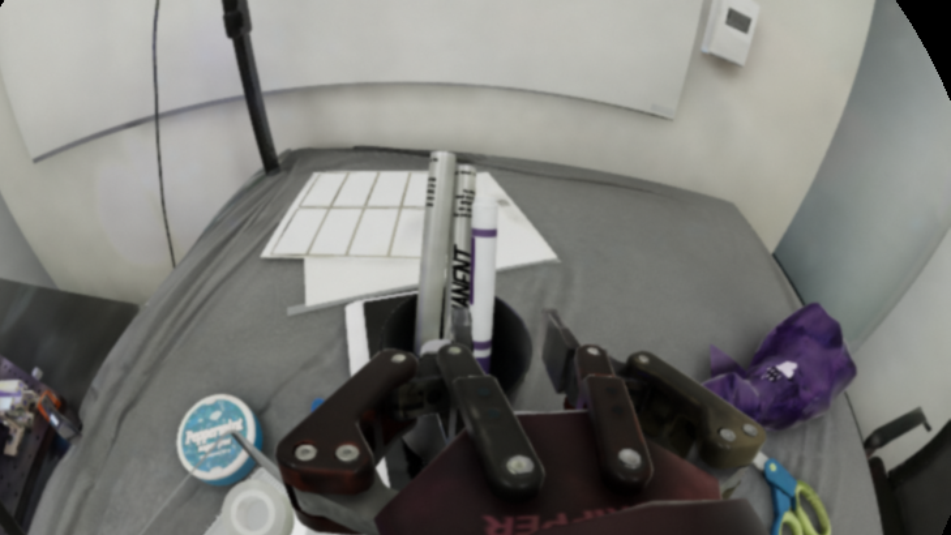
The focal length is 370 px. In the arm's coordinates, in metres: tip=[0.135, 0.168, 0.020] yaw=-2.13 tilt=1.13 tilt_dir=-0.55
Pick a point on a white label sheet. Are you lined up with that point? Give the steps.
White label sheet: pixel (358, 201)
Going straight down, the gripper lands at: (484, 411)
Offset right in the image ≈ -0.152 m
Offset up in the image ≈ 0.337 m
Image right, in the arm's axes = (cos(yaw), sin(yaw)) = (cos(-2.13), sin(-2.13)) = (-0.531, -0.848)
Image up, in the arm's axes = (-sin(yaw), cos(yaw)) = (0.848, -0.531)
Move = offset right × image right + offset up × image up = -0.152 × (-0.531, -0.848) + 0.337 × (0.848, -0.531) = (0.366, -0.050) m
New position = tip + move = (0.135, 0.168) + (0.366, -0.050) = (0.501, 0.118) m
Length of the move = √(0.366² + (-0.050)²) = 0.369 m
Lined up (within 0.02 m)? 0.369 ≥ 0.02, so no
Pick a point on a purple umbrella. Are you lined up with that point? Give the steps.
Purple umbrella: pixel (805, 386)
Going straight down, the gripper lands at: (484, 411)
Offset right in the image ≈ 0.326 m
Offset up in the image ≈ -0.003 m
Image right, in the arm's axes = (cos(yaw), sin(yaw)) = (cos(-2.13), sin(-2.13)) = (-0.531, -0.848)
Image up, in the arm's axes = (-sin(yaw), cos(yaw)) = (0.848, -0.531)
Move = offset right × image right + offset up × image up = 0.326 × (-0.531, -0.848) + (-0.003) × (0.848, -0.531) = (-0.176, -0.275) m
New position = tip + move = (0.135, 0.168) + (-0.176, -0.275) = (-0.041, -0.107) m
Length of the move = √((-0.176)² + (-0.275)²) = 0.326 m
Lined up (within 0.02 m)? 0.326 ≥ 0.02, so no
